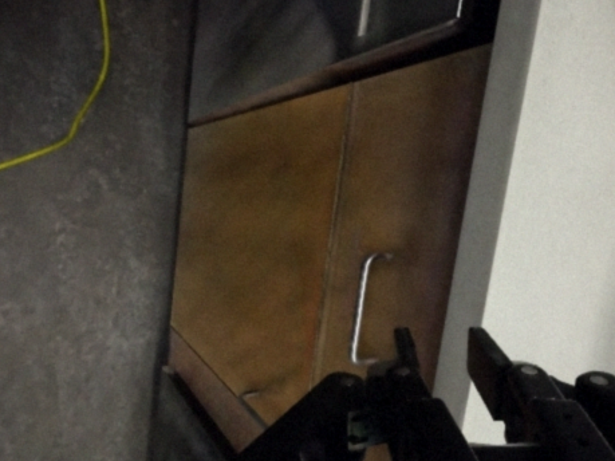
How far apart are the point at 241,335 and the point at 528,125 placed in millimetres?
493

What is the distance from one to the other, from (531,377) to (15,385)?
1040 mm

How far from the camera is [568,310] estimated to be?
1.098 ft

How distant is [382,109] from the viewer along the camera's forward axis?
1.235ft

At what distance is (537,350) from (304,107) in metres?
0.384

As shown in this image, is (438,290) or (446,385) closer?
(446,385)

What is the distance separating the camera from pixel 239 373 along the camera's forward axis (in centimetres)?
59.2

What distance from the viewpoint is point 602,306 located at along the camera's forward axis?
0.394 m

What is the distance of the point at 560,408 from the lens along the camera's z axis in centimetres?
8.3

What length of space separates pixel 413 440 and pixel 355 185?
33.5cm

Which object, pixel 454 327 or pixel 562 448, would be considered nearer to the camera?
pixel 562 448

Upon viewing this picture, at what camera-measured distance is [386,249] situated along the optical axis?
35.4cm

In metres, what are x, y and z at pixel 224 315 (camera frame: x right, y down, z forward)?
(-0.141, 0.149, 0.655)

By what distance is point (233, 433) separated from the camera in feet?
1.942

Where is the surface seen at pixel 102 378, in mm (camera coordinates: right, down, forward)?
(-486, 357, 924)

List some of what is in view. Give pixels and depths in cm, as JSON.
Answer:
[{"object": "cupboard door", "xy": [282, 162], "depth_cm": 53.2}]

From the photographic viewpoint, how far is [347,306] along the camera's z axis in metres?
0.393

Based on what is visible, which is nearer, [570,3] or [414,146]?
[570,3]
